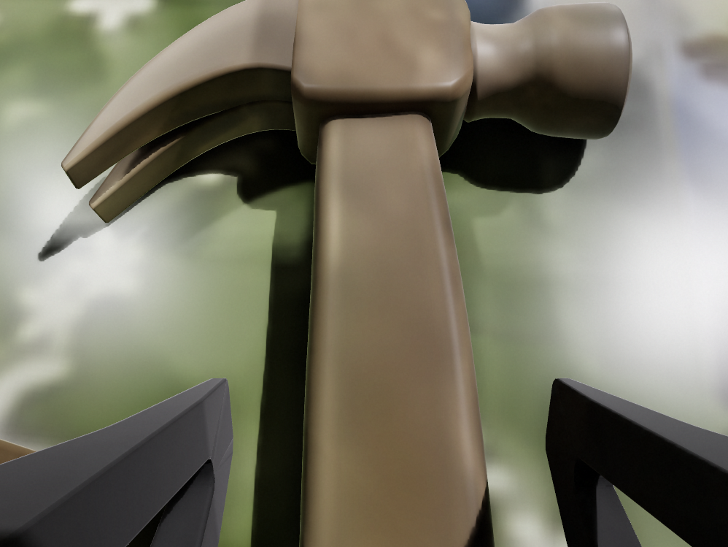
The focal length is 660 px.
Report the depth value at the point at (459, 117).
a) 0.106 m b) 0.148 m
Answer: b)
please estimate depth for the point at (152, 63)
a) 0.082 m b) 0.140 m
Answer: b)
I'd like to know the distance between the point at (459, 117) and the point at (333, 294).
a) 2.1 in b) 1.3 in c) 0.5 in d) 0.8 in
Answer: a)
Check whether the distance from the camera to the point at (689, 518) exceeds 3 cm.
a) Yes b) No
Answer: a)
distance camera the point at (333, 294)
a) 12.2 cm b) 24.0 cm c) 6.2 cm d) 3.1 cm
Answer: a)
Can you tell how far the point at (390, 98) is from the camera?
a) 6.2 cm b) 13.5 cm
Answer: b)
